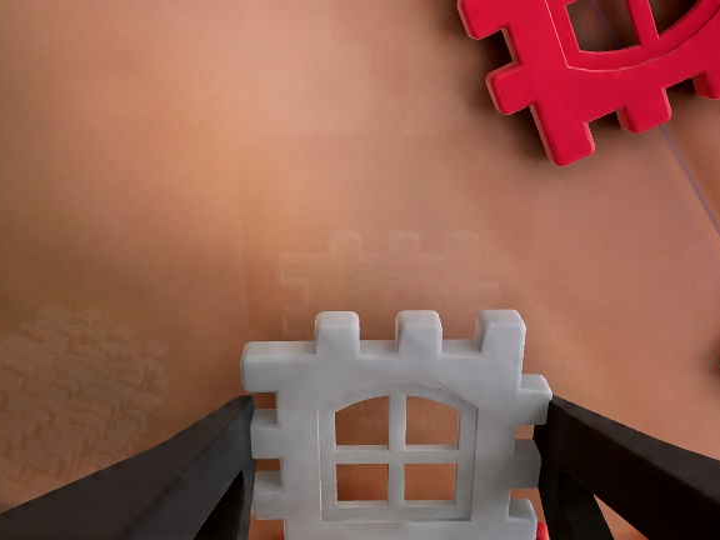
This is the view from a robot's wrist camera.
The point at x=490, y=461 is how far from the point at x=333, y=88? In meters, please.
0.07

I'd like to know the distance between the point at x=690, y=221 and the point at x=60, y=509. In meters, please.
0.12

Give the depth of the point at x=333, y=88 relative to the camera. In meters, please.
0.12

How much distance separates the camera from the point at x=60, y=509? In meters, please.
0.06

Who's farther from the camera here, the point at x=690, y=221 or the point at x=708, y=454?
point at x=708, y=454

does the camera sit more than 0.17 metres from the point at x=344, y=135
no

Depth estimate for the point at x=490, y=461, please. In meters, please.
0.12

